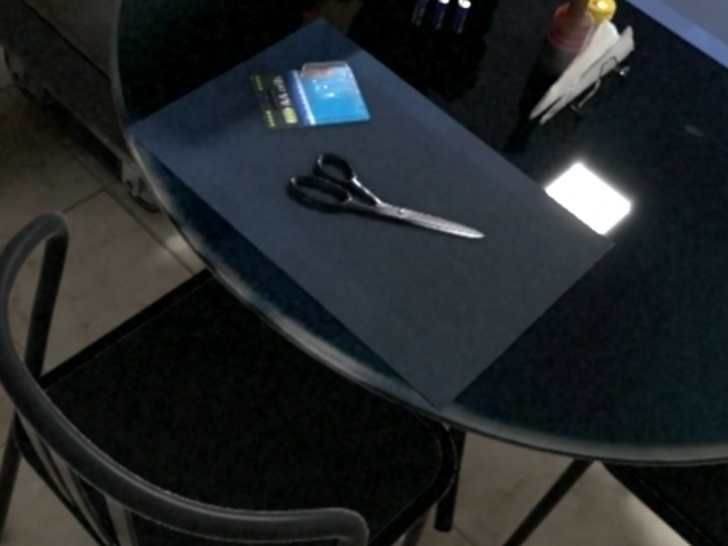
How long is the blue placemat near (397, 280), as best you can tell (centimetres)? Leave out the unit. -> 44.8
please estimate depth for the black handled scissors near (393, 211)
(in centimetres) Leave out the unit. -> 118.5
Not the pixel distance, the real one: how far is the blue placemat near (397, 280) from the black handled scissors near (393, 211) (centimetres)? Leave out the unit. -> 8.5
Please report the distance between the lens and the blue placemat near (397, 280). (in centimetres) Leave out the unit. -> 113.4
